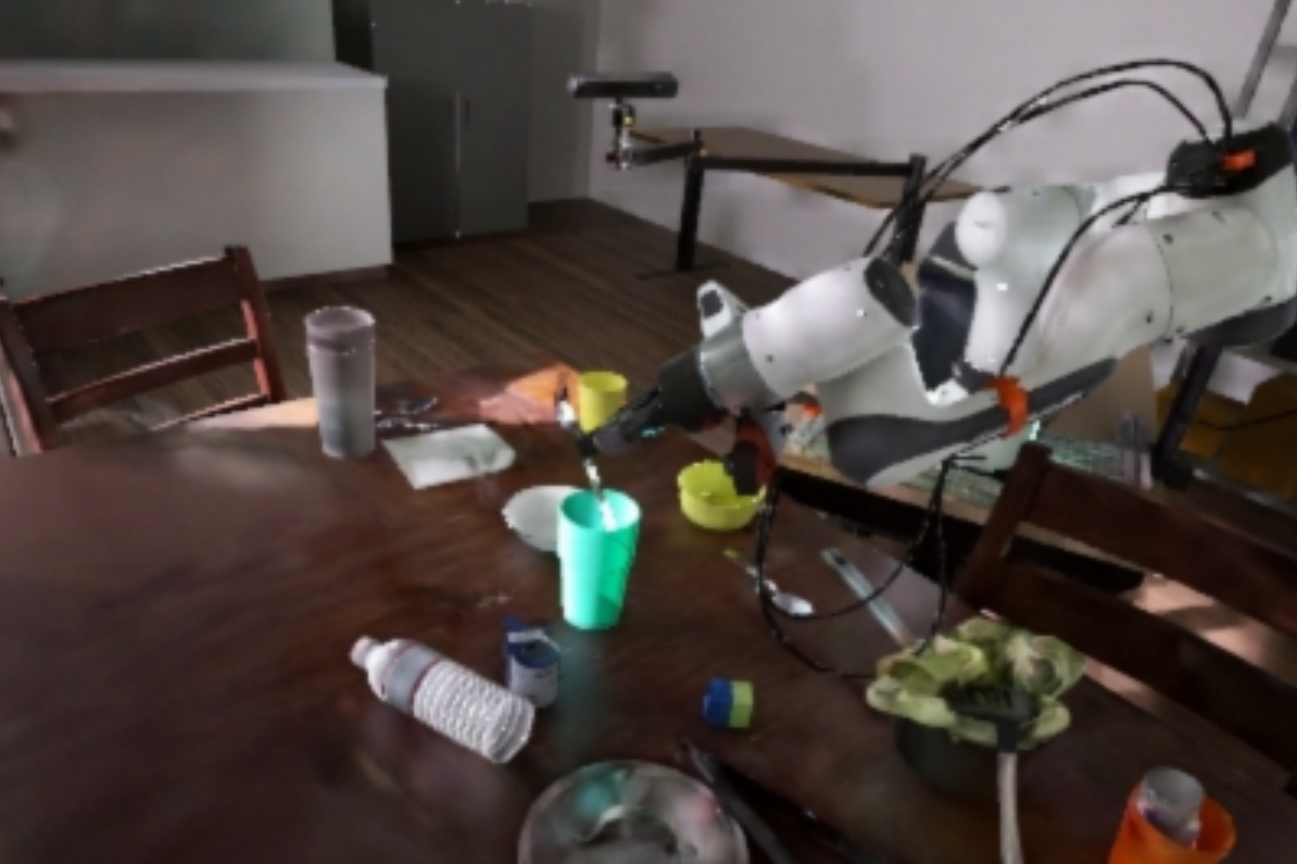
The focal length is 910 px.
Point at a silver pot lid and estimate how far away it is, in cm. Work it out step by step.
Pixel: (630, 836)
Edge pixels: (518, 859), (749, 859)
Size in the image = 749 - 518 = 231 px
Real size ≈ 19.4 cm
Distance from the camera = focal length × real size / size in the image = 910 × 19.4 / 231 = 76.4 cm
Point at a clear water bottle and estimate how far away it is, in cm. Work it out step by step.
Pixel: (399, 666)
Edge pixels: (367, 652), (527, 739)
Size in the image = √((527 - 367)² + (739 - 652)²) = 182 px
Real size ≈ 18.1 cm
Distance from the camera = focal length × real size / size in the image = 910 × 18.1 / 182 = 90.5 cm
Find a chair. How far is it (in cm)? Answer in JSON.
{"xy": [1295, 595], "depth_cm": 92.8}
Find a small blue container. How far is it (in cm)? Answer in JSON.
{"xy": [532, 673], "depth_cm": 88.1}
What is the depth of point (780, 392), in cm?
81.0
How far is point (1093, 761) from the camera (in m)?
0.91
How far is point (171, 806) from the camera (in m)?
0.77
